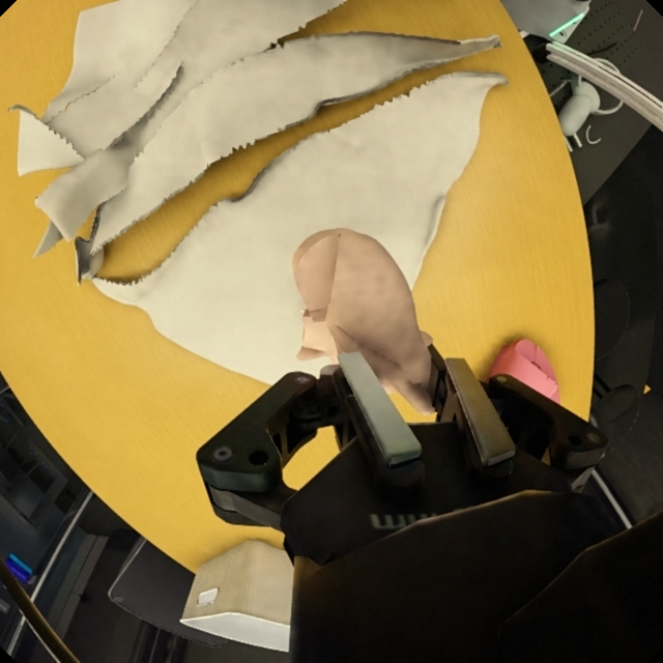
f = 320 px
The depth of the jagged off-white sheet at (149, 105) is 20.4 cm.
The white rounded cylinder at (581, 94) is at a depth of 26.1 cm.
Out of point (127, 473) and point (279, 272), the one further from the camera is point (127, 473).
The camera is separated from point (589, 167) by 34.2 cm.
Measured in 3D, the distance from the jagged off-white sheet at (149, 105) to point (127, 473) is 53.5 cm.
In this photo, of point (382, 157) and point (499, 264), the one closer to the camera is point (382, 157).
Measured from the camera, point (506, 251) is 28.0 cm away.
